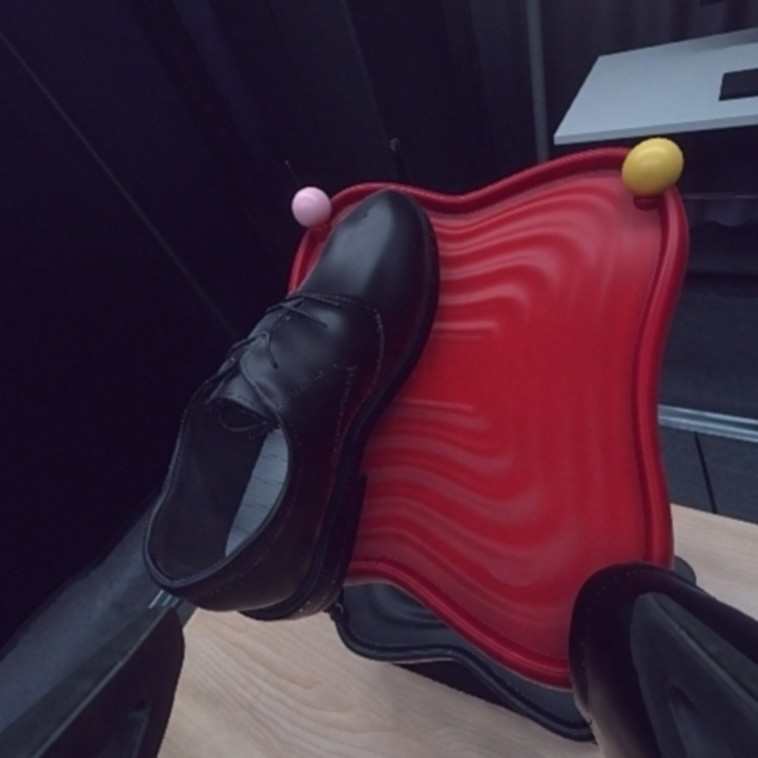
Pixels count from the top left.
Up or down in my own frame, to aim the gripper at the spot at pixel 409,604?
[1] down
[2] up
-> 1
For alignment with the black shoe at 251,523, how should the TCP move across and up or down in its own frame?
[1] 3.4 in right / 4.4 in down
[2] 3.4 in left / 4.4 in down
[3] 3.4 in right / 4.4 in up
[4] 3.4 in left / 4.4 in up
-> 2
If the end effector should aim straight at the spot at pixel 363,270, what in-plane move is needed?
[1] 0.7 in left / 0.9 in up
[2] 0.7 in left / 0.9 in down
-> 1
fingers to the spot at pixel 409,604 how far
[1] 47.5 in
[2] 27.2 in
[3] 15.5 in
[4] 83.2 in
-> 3
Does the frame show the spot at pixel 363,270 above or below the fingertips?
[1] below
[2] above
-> 2
